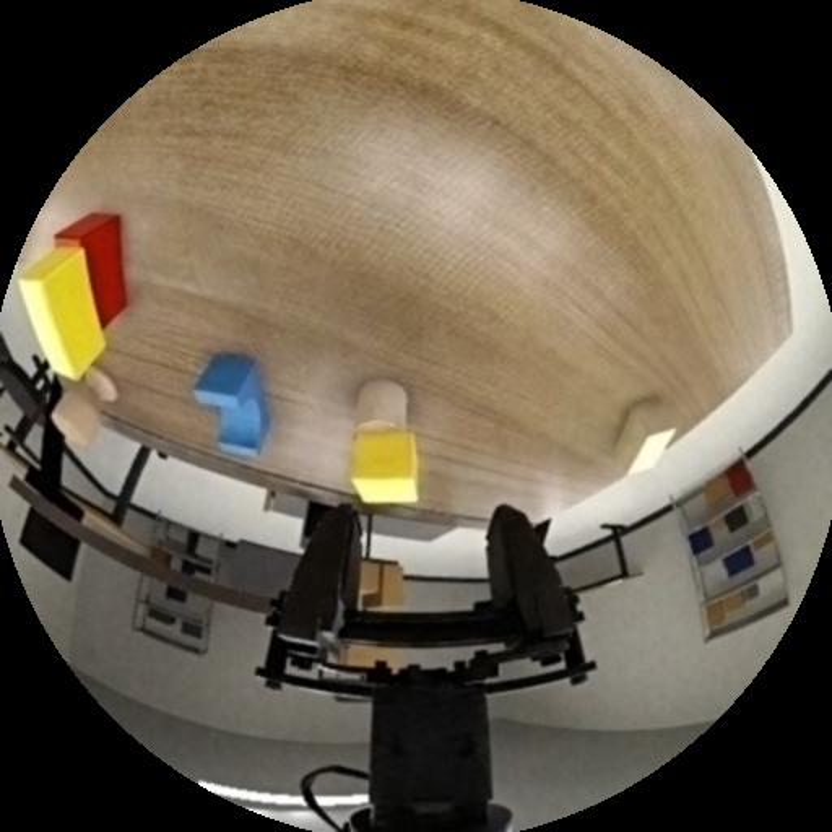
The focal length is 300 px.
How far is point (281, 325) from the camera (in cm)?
13.6
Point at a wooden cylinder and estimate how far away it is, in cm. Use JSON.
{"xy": [385, 408], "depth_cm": 15.3}
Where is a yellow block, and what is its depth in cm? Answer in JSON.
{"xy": [376, 454], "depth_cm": 14.3}
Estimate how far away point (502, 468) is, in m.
0.246
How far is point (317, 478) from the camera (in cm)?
26.1
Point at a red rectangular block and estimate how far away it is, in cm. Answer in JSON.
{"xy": [111, 306], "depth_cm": 9.3}
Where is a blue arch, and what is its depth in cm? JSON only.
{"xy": [228, 385], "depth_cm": 13.5}
